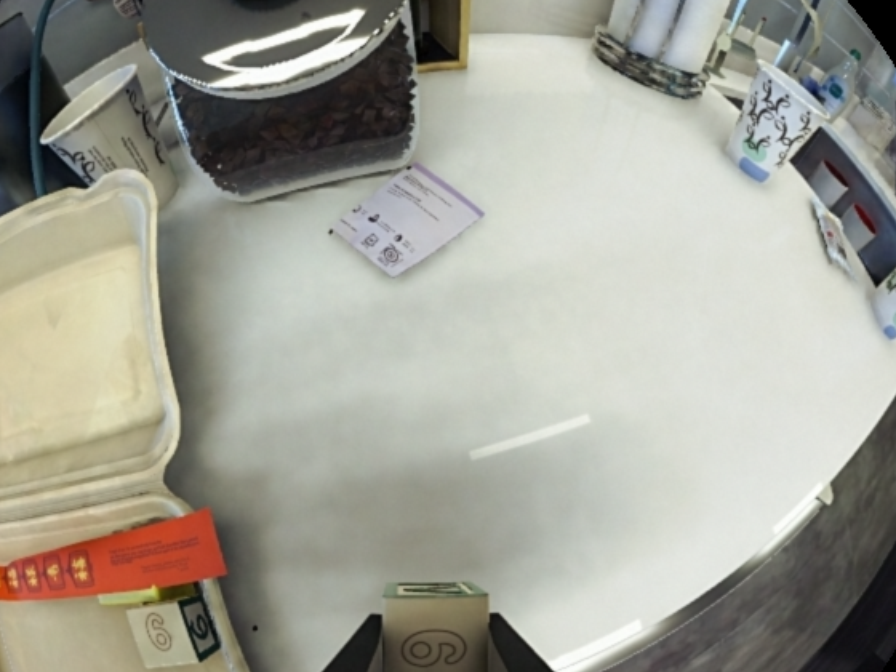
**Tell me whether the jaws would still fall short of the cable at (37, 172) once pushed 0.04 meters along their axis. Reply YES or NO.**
YES.

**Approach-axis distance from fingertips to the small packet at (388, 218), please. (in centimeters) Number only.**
14.7

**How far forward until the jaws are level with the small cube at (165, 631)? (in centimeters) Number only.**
0.7

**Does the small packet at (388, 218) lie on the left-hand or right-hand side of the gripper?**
left

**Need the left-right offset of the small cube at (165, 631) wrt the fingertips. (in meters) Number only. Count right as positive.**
-0.111

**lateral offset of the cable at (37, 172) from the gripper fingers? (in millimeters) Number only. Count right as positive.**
-270

